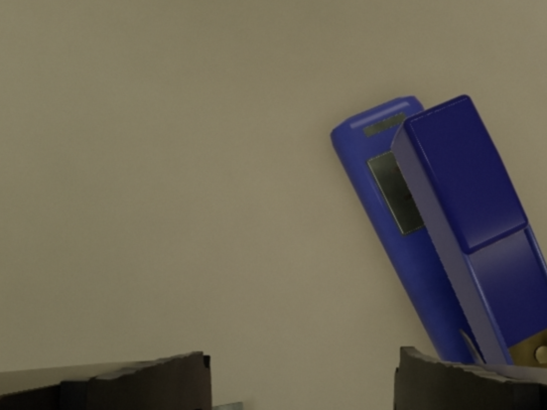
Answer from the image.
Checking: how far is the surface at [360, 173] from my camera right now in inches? 8.6 in.
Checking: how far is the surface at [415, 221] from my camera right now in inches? 8.4 in.
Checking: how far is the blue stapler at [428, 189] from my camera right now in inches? 7.0 in.
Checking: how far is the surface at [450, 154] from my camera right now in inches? 6.9 in.
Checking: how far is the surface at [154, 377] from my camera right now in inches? 3.2 in.
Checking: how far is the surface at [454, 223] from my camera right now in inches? 6.8 in.
